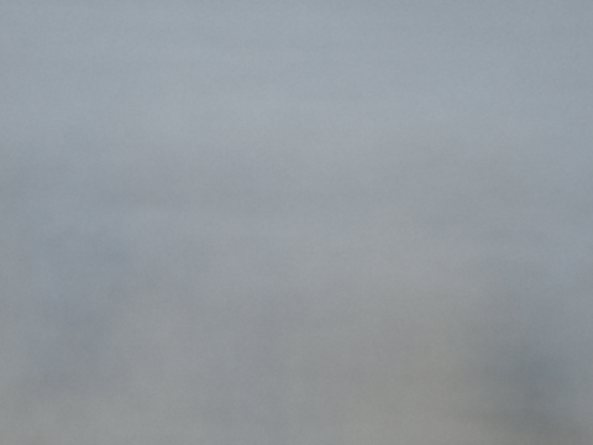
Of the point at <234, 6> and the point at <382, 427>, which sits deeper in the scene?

the point at <382, 427>

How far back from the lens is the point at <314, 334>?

7.6 cm

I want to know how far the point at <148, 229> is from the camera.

6.6 cm

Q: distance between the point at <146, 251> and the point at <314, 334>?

2.5 cm

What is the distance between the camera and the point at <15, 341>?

7.9 cm

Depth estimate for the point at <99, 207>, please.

6.4 cm

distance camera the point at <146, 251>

6.8 cm

